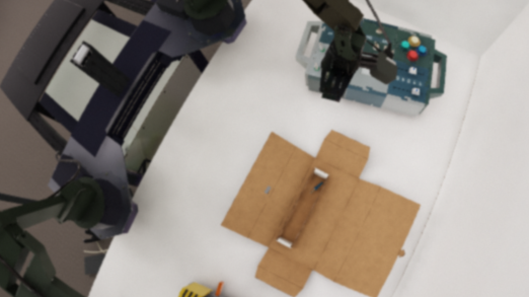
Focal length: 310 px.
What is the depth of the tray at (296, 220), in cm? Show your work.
Real span ≈ 19.8 cm
Edge pixels: (283, 244), (322, 171)
Span in pixels = √((322 − 283)² + (244 − 171)²) = 83 px
Depth = focal length × real span / span in pixels = 310 × 19.8 / 83 = 74.0 cm
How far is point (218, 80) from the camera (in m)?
0.864
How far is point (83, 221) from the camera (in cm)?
55.2
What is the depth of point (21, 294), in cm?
23.2
